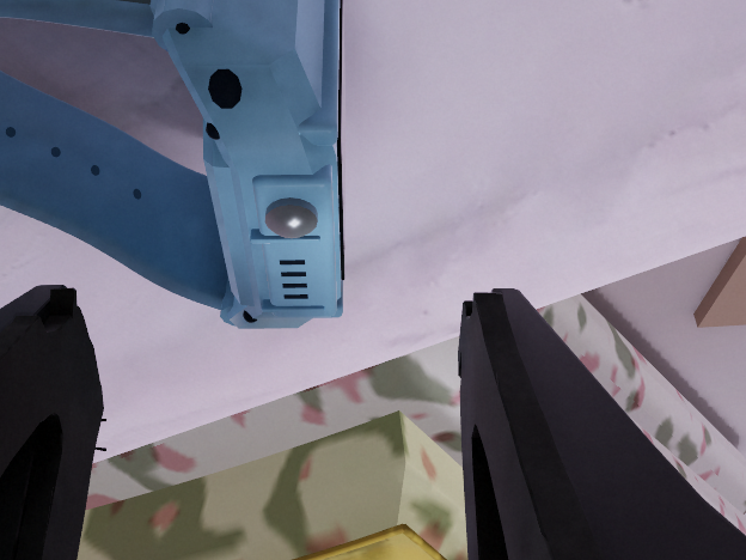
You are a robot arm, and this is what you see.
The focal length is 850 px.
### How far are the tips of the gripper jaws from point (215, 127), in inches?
About 0.9 in.

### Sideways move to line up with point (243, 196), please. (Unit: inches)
Left: 0.2 in.

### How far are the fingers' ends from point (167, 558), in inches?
About 17.0 in.

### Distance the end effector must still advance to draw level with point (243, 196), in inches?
About 0.5 in.

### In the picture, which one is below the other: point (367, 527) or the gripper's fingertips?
Point (367, 527).

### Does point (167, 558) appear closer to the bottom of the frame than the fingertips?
Yes.

